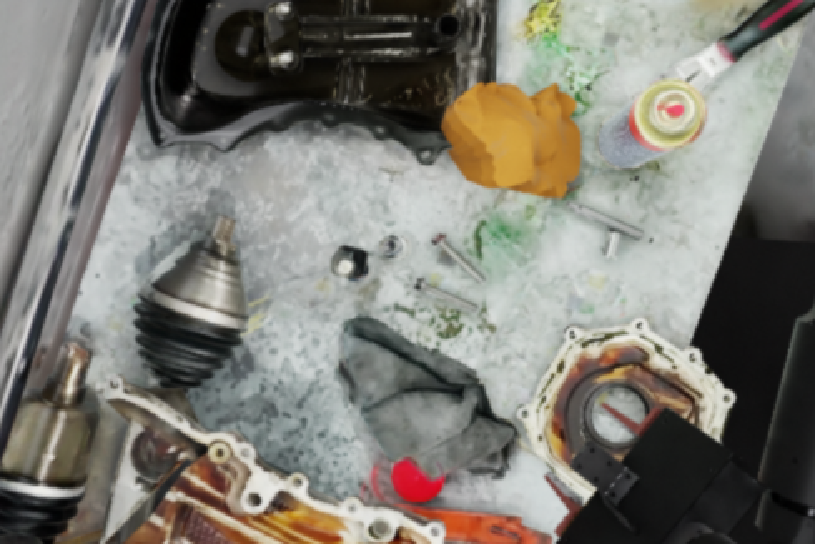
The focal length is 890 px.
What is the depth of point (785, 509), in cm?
46.3
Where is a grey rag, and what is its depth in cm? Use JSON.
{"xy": [443, 405], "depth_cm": 82.9}
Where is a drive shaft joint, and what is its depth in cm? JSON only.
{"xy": [205, 301], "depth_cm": 78.7}
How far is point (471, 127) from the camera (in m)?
0.770
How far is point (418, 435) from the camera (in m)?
0.832
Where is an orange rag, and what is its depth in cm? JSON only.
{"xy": [543, 153], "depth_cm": 78.3}
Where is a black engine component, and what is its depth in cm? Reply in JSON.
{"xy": [286, 35], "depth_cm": 82.2}
